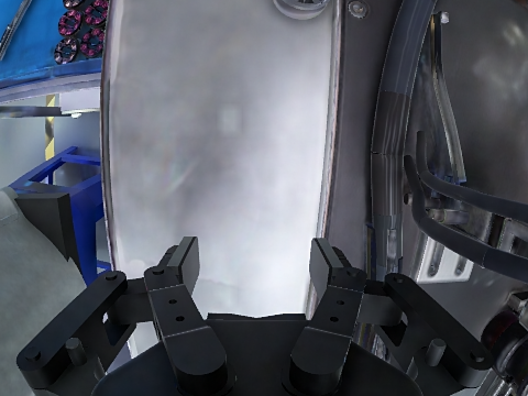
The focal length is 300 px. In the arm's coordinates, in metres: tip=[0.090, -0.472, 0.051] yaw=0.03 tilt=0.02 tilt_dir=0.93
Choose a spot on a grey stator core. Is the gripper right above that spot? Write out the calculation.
Grey stator core: at (298, 9)
Going straight down, the gripper lands at: (253, 225)
Error right in the picture ≈ 0.023 m
Error up in the picture ≈ 0.140 m
Picture right, in the arm's axes = (cos(yaw), sin(yaw)) = (cos(0.03), sin(0.03)) = (1.000, 0.030)
Picture up, in the arm's axes = (-sin(yaw), cos(yaw)) = (-0.030, 1.000)
Move = error right × picture right + error up × picture up = 0.023 × (1.000, 0.030) + 0.140 × (-0.030, 1.000) = (0.019, 0.141) m
Target = tip + move = (0.090, -0.472) + (0.019, 0.141) = (0.109, -0.331) m
Length of the move = √(0.019² + 0.141²) = 0.142 m
Lined up (within 0.02 m)? 0.142 ≥ 0.02, so no
